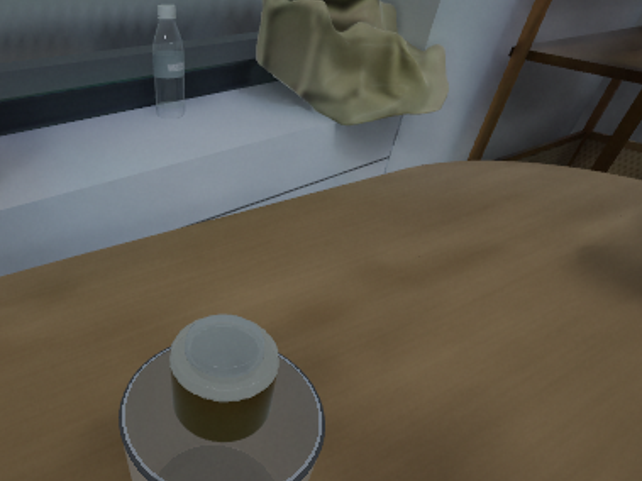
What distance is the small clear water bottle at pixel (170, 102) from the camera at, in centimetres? Estimated at 80.5 centimetres.
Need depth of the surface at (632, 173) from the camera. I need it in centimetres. 171.6 centimetres or so.
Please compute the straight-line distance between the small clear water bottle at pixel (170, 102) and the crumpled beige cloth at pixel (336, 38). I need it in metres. It's about 0.311 metres.
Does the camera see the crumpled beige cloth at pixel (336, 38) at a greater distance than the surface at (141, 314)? yes
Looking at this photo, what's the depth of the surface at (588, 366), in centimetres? 30.0 centimetres.
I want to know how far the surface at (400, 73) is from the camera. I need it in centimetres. Close to 90.1 centimetres.
